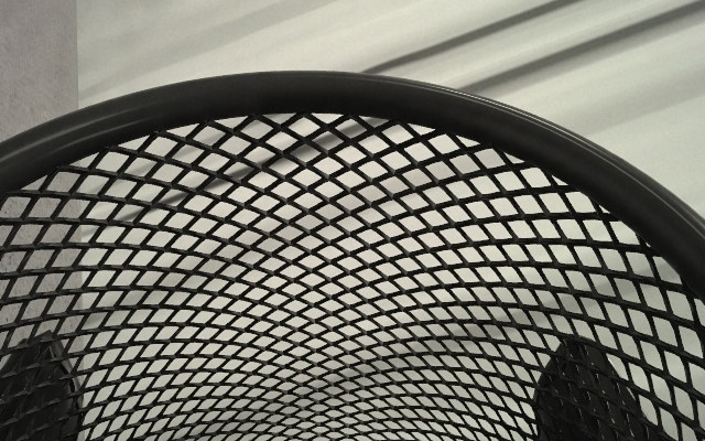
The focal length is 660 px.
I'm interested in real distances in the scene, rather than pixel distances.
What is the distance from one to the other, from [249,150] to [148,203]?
0.050ft

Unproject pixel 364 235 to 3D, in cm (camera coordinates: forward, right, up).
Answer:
(69.6, 1.2, -1.6)

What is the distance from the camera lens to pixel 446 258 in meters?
0.666

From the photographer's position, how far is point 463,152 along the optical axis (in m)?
0.084

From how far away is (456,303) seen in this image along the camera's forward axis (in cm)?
10.2

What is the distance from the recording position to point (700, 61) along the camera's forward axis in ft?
2.265

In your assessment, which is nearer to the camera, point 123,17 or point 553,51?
point 553,51

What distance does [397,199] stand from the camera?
93mm

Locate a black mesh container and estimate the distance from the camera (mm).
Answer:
[49,149], 75 mm

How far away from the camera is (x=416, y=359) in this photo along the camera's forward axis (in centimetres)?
62.8

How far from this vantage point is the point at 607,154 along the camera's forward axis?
0.073 metres

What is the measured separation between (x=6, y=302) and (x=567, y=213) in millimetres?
67

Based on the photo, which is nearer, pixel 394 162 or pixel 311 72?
pixel 311 72

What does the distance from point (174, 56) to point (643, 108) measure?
630 millimetres

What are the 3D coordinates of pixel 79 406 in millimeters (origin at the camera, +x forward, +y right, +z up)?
(117, -48, -33)

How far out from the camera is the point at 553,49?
75.6cm

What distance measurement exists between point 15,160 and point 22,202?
26.10 inches

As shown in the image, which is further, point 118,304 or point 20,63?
point 20,63
